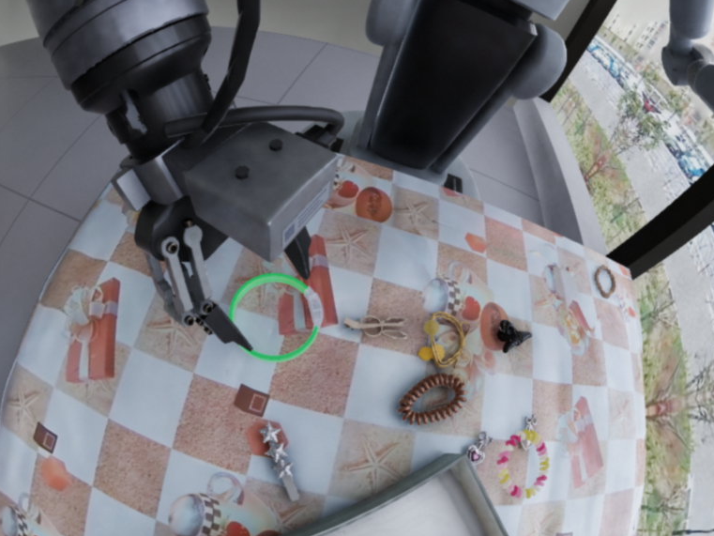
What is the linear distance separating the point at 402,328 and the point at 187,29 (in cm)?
27.8

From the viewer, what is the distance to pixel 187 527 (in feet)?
0.57

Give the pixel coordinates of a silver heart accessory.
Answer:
(474, 459)

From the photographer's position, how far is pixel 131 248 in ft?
0.88

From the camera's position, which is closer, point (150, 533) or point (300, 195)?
point (300, 195)

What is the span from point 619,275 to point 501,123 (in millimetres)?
1471

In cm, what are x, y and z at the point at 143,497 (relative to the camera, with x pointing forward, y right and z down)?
(17.3, -17.3, 18.6)

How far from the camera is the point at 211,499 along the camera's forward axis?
19.0 cm

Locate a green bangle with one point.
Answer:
(316,313)

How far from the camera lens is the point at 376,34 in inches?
13.96

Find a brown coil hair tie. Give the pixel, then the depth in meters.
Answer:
(459, 386), 0.265 meters

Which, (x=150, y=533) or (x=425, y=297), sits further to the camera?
(x=425, y=297)

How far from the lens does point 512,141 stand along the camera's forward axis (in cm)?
150.7

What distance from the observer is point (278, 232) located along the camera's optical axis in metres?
0.11

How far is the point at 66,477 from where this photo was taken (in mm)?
155

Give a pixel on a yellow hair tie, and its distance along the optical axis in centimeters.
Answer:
(435,355), 28.6 centimeters

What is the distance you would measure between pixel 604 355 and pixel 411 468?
0.30 metres

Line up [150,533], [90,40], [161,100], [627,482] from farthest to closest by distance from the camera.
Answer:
1. [627,482]
2. [150,533]
3. [161,100]
4. [90,40]

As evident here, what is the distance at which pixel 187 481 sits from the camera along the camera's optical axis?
19.3 centimetres

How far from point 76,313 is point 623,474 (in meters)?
0.63

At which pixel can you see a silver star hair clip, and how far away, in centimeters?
[272, 439], 21.9 centimeters

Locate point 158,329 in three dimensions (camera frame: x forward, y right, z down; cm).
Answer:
(24.4, -17.5, 5.5)

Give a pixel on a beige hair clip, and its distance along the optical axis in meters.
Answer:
(355, 324), 0.282 meters
